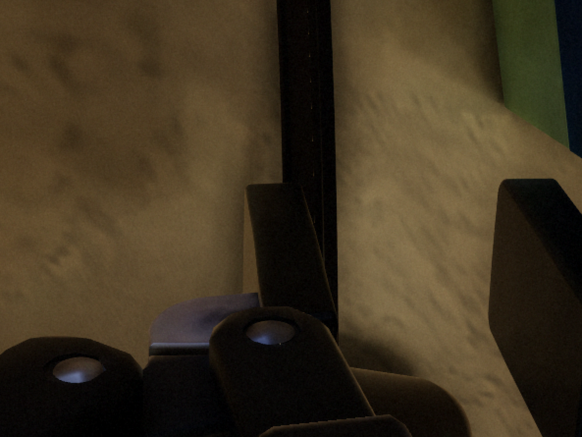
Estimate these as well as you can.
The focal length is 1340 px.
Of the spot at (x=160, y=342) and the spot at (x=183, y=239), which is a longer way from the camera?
spot at (x=183, y=239)
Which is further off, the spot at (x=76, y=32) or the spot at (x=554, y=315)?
spot at (x=76, y=32)
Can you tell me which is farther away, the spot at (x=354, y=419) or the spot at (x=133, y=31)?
spot at (x=133, y=31)
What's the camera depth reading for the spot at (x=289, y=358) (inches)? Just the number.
4.8
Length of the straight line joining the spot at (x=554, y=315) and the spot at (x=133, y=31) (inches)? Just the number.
2.7
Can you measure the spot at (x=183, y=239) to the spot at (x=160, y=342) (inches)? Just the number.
2.3
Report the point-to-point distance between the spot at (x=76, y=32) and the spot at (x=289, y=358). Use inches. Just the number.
2.9
